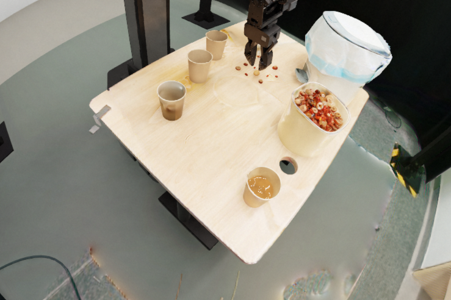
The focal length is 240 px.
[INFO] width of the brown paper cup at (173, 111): 59 millimetres.
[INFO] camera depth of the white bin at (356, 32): 477 millimetres.
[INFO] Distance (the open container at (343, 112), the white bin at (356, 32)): 241 millimetres.
